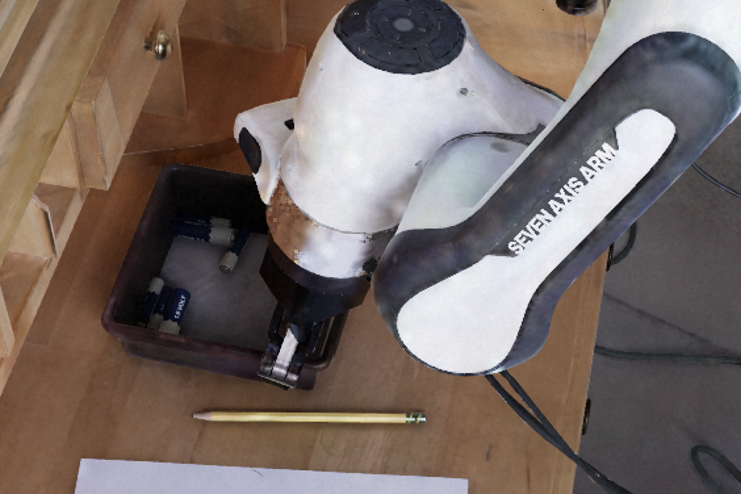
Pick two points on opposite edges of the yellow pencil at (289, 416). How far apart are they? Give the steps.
Real span ≈ 17.3 cm
Edge pixels: (190, 416), (426, 418)
Apparent span = √((426 - 190)² + (418 - 416)²) = 236 px
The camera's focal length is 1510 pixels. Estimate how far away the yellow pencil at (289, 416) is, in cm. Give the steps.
Distance from the camera = focal length × real span / apparent span = 1510 × 17.3 / 236 = 110.7 cm
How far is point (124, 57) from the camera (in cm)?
101.5
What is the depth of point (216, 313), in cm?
116.8
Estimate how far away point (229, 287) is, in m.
1.18
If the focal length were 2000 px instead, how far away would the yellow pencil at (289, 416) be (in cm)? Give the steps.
Distance from the camera = focal length × real span / apparent span = 2000 × 17.3 / 236 = 146.6 cm
